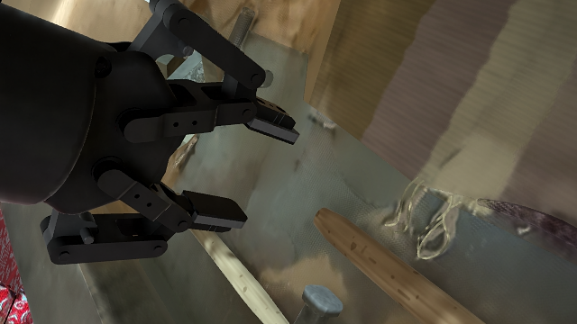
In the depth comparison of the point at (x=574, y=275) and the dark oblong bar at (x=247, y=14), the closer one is the point at (x=574, y=275).
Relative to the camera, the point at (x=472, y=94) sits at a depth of 38.7 cm.
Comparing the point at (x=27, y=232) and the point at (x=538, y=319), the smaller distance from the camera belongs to the point at (x=538, y=319).
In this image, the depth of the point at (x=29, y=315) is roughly 77.8 cm.
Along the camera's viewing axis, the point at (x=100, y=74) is 20.7 cm out.
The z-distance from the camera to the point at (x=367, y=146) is 44.8 cm.
